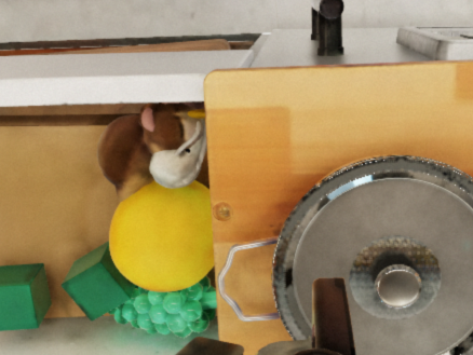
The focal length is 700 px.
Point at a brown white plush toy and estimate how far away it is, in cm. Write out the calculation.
Position in the image: (176, 150)
Edge pixels: (144, 105), (163, 186)
Apparent size = sqrt((163 - 144)**2 + (186 - 105)**2) = 83 px
Physical size ~ 4.1 cm
Depth = focal length * physical size / apparent size = 700 * 4.1 / 83 = 34.6 cm
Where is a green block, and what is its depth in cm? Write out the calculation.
Position in the image: (25, 309)
Edge pixels: (13, 265), (18, 330)
Apparent size = sqrt((18 - 13)**2 + (330 - 265)**2) = 65 px
Physical size ~ 4.0 cm
Depth = focal length * physical size / apparent size = 700 * 4.0 / 65 = 43.1 cm
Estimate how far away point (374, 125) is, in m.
0.297
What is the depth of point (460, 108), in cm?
29.4
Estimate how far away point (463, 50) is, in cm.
39.6
